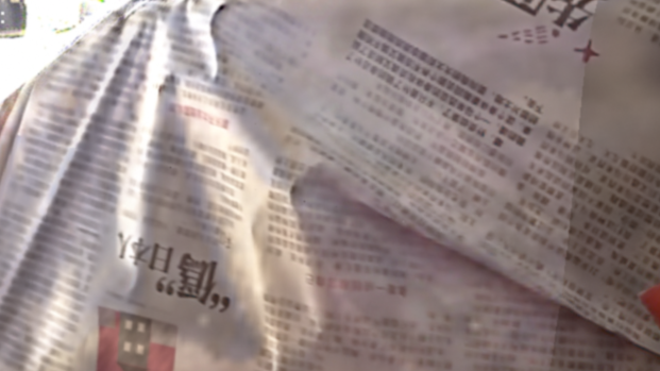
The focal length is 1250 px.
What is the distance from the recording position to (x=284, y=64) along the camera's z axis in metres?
0.48

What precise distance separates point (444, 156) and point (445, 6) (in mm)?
56

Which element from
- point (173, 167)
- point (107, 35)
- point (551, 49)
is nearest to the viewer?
point (551, 49)

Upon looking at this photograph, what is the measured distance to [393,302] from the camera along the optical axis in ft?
1.49

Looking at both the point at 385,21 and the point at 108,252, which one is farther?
the point at 108,252

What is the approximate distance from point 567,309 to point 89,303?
19.6cm

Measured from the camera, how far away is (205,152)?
19.32 inches

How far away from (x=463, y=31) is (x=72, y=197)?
187 mm

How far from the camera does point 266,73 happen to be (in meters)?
0.48

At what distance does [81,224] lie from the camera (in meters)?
0.53

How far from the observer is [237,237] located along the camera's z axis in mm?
478

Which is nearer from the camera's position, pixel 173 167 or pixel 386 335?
pixel 386 335

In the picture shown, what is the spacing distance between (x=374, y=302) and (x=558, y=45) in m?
0.12

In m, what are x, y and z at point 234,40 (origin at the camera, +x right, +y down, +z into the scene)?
(-0.038, -0.057, 0.489)

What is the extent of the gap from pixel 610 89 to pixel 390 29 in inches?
3.34

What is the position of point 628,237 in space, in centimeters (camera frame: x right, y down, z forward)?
(10.7, 1.9, 45.0)

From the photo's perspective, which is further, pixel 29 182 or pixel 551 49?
pixel 29 182

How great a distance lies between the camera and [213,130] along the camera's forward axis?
48.4 centimetres

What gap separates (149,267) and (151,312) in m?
0.02

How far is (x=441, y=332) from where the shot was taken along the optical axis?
457mm

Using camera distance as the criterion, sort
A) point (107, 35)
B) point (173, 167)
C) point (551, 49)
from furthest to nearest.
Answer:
point (107, 35)
point (173, 167)
point (551, 49)

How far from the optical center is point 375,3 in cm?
47.7

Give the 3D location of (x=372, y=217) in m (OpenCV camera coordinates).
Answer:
(0.015, 0.012, 0.453)
